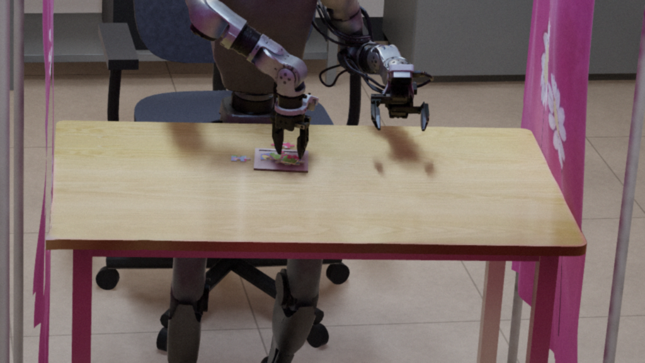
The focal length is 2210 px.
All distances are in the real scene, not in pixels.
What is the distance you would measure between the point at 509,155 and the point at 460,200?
0.902 feet

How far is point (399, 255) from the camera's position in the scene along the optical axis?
13.765 ft

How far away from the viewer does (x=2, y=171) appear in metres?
3.924

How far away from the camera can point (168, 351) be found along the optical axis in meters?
4.776

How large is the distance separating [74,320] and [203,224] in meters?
0.304

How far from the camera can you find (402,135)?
463.9 cm

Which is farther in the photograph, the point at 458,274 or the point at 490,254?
the point at 458,274

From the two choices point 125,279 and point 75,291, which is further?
point 125,279

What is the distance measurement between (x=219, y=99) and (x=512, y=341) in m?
0.984

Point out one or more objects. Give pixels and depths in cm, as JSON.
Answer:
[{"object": "white puzzle board", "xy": [261, 165], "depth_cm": 443.9}]

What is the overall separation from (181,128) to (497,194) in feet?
2.278

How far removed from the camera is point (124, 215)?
418.0 centimetres

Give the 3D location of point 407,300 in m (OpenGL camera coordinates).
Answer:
(0.217, -0.301, -5.613)

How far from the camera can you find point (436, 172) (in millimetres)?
4464

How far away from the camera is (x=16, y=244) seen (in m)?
4.904

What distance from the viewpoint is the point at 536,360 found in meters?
4.303

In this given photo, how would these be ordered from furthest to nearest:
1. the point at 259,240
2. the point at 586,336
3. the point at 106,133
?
the point at 586,336 > the point at 106,133 > the point at 259,240

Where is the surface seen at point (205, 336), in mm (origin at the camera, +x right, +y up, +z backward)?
(-285, -375, -5366)
